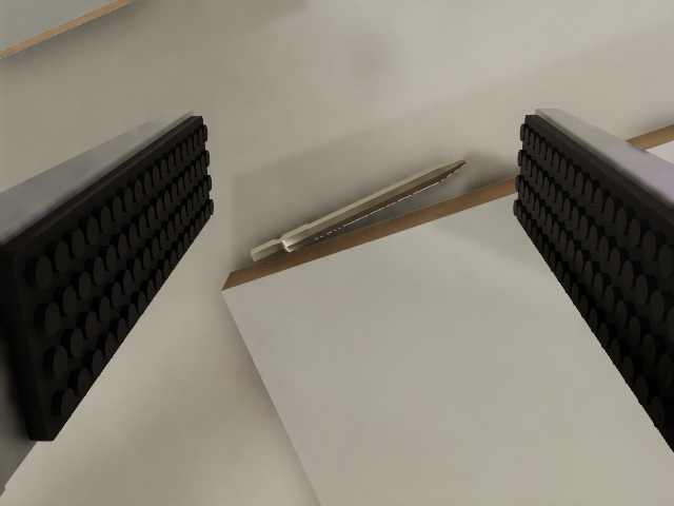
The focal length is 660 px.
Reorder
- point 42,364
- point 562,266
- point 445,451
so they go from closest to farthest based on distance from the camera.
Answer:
1. point 42,364
2. point 562,266
3. point 445,451

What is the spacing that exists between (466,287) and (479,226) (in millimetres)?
20

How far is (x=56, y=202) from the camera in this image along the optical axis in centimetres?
7.1

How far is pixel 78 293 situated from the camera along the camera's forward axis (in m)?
0.07

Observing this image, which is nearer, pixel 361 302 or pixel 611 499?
pixel 361 302

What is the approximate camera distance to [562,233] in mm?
96

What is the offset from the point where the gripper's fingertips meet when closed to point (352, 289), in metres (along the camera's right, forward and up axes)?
(0.000, 0.074, -0.029)

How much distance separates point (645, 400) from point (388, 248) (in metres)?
0.13

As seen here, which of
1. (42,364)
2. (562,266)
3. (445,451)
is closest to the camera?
(42,364)

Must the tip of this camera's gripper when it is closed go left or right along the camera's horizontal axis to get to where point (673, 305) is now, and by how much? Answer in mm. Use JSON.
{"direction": "right", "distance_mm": 27}

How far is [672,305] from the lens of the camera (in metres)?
0.06

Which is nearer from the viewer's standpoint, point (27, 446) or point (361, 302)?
point (27, 446)

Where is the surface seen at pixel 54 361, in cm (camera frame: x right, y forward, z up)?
(-2.7, 6.4, -1.0)

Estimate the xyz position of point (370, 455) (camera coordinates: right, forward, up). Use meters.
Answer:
(0.011, 0.226, -0.069)

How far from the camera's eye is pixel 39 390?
0.06 m

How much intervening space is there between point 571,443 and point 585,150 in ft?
0.51

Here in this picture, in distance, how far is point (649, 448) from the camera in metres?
0.22

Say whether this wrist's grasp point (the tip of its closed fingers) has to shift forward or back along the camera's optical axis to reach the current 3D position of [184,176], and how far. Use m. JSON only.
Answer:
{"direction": "back", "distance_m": 0.022}

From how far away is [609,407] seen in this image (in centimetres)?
21.6

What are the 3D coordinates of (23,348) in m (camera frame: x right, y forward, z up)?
(-0.029, 0.061, -0.009)

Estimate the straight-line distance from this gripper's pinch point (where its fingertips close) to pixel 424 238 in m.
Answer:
0.07

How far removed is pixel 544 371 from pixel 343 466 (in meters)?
0.07

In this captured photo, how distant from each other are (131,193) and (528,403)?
0.17 m

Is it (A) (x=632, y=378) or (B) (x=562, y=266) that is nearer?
(A) (x=632, y=378)

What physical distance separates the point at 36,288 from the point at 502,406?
183 mm

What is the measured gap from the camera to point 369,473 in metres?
0.23

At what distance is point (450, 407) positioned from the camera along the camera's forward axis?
0.22 metres
